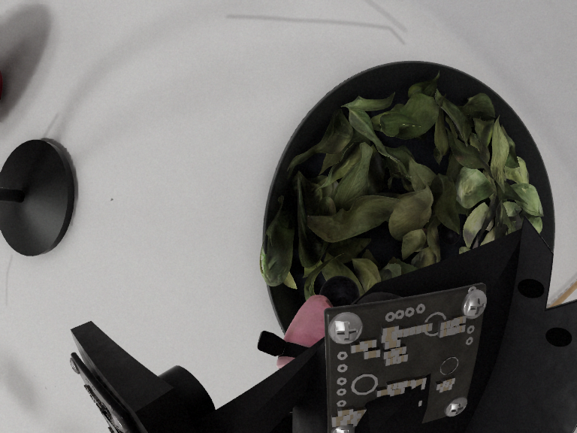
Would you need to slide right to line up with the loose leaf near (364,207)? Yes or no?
yes
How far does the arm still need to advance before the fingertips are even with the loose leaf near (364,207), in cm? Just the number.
5.6
